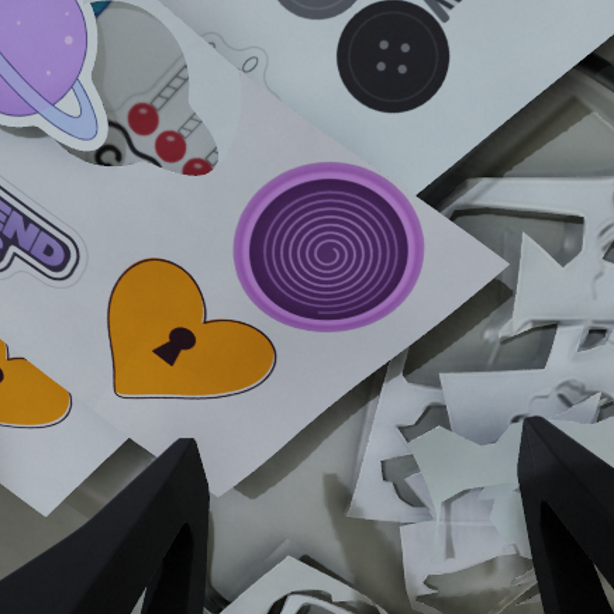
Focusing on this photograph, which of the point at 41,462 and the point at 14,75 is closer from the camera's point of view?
the point at 14,75

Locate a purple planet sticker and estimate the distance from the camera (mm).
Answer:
[26, 45], 111 mm

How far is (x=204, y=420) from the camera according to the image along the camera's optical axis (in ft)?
0.51

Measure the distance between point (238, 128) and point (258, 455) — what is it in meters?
0.08

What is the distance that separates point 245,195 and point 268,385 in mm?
47

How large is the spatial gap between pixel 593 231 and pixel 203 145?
8.6 centimetres

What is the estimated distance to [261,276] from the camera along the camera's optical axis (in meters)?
0.13

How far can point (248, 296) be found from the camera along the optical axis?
0.14 m

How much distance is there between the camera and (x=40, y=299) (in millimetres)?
138

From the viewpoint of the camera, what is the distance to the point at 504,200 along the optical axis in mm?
133

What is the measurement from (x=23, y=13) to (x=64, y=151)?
29 mm

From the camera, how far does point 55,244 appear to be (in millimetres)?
131

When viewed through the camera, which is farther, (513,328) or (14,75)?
(513,328)

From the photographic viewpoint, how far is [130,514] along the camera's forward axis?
81 mm

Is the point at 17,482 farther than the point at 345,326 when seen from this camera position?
Yes

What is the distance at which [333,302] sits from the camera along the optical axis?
13.7 cm

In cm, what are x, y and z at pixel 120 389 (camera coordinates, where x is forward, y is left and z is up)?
(15.0, 4.4, -2.0)

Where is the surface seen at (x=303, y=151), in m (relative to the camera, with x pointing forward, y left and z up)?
(0.120, 0.001, 0.029)
